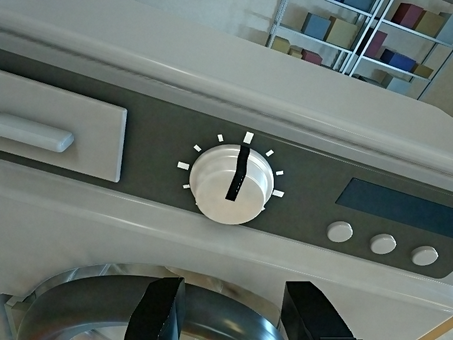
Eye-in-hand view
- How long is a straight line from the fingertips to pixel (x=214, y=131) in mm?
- 84 millimetres.
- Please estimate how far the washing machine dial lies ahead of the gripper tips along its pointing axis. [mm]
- 25 millimetres.
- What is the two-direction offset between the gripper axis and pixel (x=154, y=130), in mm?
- Left: 44 millimetres, then up: 72 millimetres.
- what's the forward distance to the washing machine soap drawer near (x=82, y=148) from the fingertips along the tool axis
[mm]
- 44 millimetres.
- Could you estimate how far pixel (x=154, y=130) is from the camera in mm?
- 156 millimetres.
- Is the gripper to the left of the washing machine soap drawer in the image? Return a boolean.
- False
